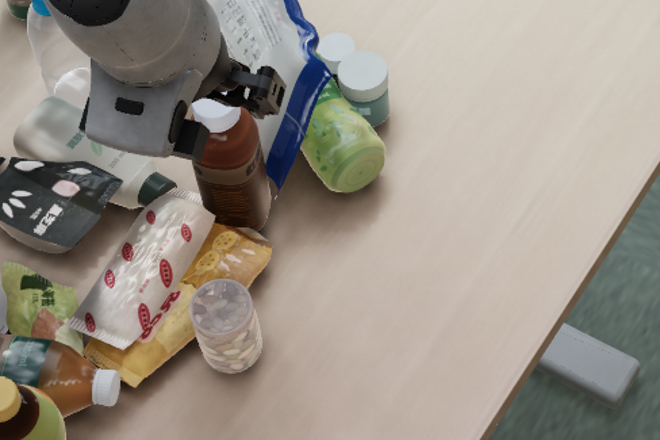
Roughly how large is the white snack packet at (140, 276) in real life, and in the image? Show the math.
Actual span ≈ 16.0 cm
Edges: (98, 339), (196, 193)
Span in pixels = sqrt((196 - 98)^2 + (339 - 193)^2) = 176 px
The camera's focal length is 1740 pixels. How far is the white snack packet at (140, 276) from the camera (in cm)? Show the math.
Distance from the camera = focal length * actual span / span in pixels = 1740 * 16.0 / 176 = 158.2 cm
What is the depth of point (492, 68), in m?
1.634
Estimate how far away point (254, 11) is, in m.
1.547
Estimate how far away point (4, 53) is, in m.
1.694
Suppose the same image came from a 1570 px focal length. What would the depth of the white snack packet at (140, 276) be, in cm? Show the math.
Distance from the camera = focal length * actual span / span in pixels = 1570 * 16.0 / 176 = 142.7 cm
